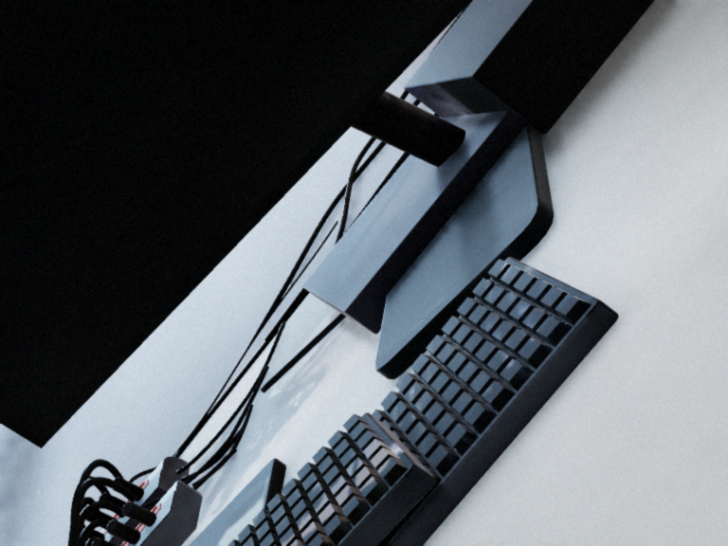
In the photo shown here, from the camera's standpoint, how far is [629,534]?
73.3 centimetres

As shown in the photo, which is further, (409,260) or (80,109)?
(409,260)

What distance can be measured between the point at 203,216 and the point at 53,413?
0.19 m

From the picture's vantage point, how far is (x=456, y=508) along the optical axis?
889 mm

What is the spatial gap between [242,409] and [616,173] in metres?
0.42

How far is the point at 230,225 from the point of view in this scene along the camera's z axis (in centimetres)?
101.4

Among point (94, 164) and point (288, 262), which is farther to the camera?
point (288, 262)

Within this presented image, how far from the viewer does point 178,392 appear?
1.47m

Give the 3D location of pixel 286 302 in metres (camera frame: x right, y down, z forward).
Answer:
(-0.060, 0.023, 1.367)

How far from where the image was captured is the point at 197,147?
0.99m

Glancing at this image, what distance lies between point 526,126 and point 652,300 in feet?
0.96

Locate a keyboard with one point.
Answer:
(375, 475)

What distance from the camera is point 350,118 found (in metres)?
0.97

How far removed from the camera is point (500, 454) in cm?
88.2

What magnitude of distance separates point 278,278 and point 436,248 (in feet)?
1.10

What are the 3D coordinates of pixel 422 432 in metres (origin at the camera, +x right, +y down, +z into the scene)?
(0.031, 0.084, 0.930)

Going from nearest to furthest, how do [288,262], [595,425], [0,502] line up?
1. [595,425]
2. [288,262]
3. [0,502]

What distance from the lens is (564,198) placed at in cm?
102.3
